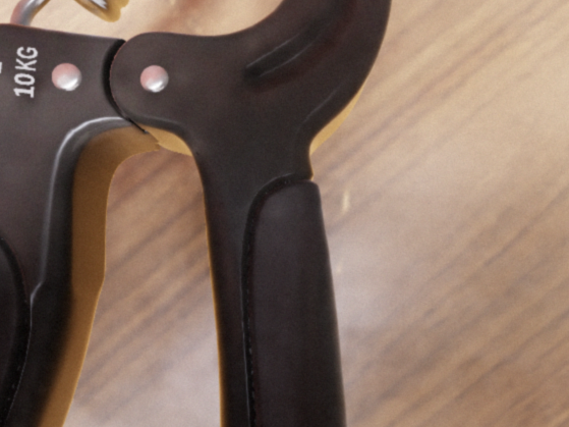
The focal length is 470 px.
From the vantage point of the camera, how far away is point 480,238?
131 mm

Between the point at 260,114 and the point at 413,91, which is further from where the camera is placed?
the point at 413,91

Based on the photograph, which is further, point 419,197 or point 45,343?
point 419,197

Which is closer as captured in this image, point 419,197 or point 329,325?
point 329,325

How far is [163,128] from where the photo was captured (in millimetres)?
69

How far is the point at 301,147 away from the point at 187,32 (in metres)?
0.084

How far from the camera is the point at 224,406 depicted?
0.066 metres

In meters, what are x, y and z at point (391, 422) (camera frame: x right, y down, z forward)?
(0.029, 0.057, 0.128)

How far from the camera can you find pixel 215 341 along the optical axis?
129mm

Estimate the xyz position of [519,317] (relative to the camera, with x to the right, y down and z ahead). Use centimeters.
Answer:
(6.5, 2.9, 13.0)

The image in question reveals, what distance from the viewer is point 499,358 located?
12.9 centimetres

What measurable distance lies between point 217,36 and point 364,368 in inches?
3.78

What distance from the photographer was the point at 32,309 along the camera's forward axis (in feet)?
0.214

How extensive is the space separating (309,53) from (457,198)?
0.078 meters

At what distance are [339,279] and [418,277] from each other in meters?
0.022

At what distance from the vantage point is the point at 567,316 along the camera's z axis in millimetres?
130

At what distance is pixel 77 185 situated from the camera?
0.071m

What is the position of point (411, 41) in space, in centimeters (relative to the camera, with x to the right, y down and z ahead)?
(3.6, -4.9, 13.5)

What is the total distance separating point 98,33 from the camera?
0.442 feet

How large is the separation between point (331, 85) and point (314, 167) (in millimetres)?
63
